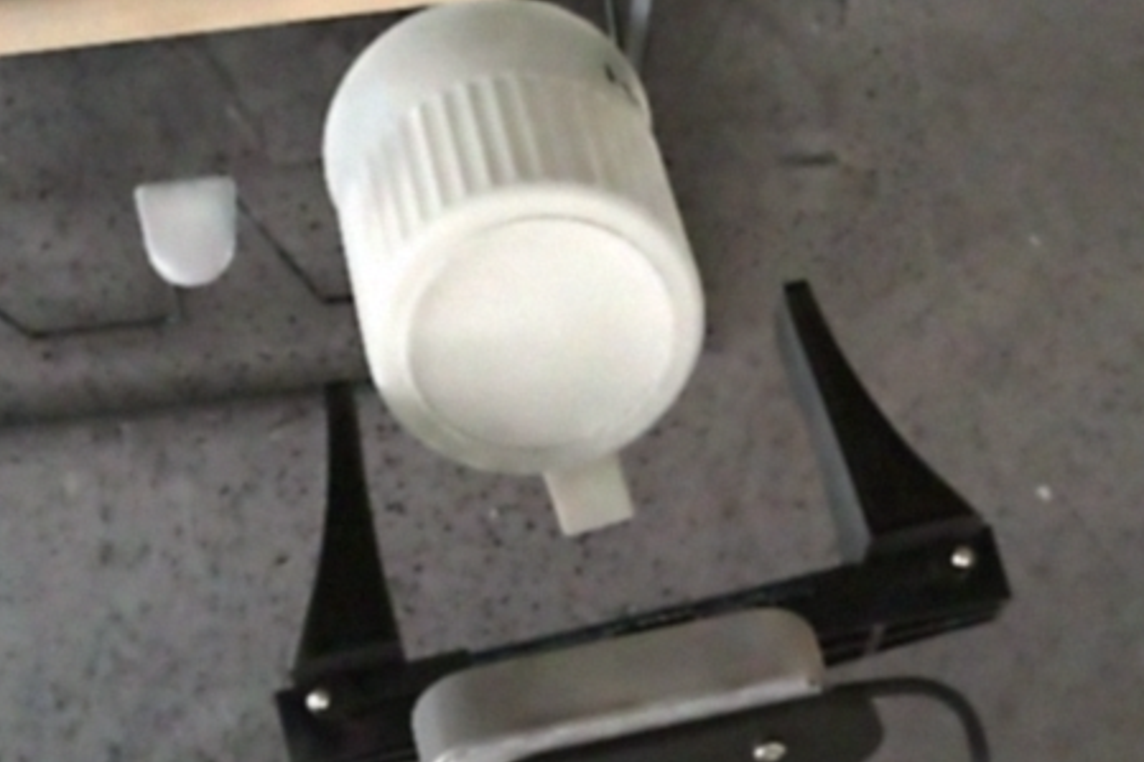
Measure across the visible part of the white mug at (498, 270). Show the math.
Actual size ≈ 7.4 cm
Opposite edges: (359, 306), (682, 225)
Size in pixels = √((682 - 359)² + (306 - 225)²) = 333 px
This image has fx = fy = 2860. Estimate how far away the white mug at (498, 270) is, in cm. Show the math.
Distance = focal length × actual size / size in pixels = 2860 × 7.4 / 333 = 63.6 cm
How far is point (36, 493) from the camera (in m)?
0.784
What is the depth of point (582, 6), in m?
0.807
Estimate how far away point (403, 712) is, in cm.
61.4
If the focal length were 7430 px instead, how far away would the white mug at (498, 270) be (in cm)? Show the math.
Distance = focal length × actual size / size in pixels = 7430 × 7.4 / 333 = 165.1 cm
